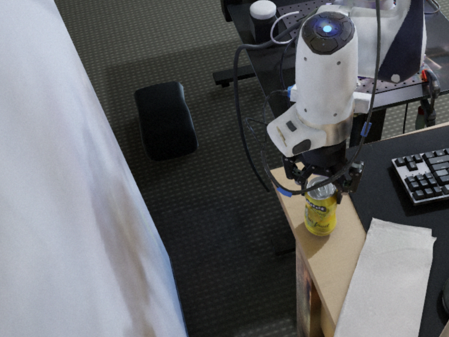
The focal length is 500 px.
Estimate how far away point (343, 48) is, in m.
0.634
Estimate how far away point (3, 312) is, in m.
0.409
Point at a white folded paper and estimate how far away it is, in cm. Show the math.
Pixel: (376, 281)
Opposite edges: (348, 287), (423, 303)
Apparent size = sqrt((423 - 348)^2 + (303 - 287)^2) = 77 px
Physical size ≈ 13.5 cm
Depth = focal length * physical size / apparent size = 500 * 13.5 / 77 = 87.7 cm
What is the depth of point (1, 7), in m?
0.665
